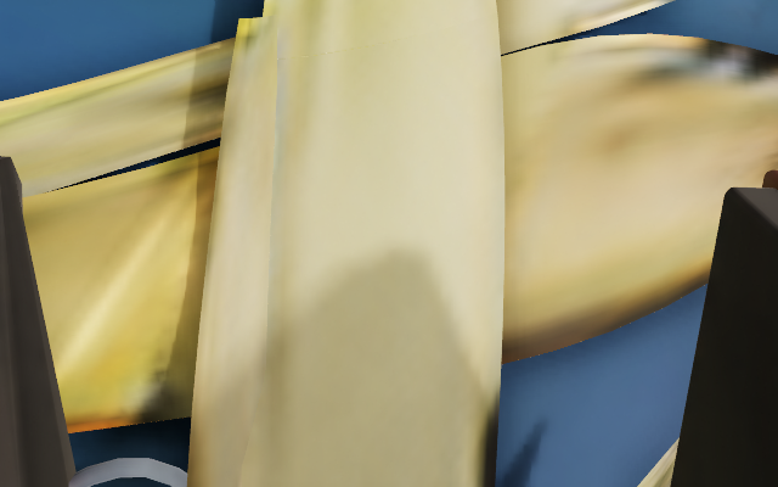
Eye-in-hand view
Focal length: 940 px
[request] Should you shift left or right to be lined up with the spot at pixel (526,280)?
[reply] right
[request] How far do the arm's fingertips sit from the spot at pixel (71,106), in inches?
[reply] 2.5
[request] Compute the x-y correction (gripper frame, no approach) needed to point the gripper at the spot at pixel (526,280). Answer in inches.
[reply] right by 0.7; down by 0.5
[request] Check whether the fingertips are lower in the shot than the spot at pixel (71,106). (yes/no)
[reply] Yes
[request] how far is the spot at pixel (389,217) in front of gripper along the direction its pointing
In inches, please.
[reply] 1.4
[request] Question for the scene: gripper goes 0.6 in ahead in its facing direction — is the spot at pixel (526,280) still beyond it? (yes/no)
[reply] Yes
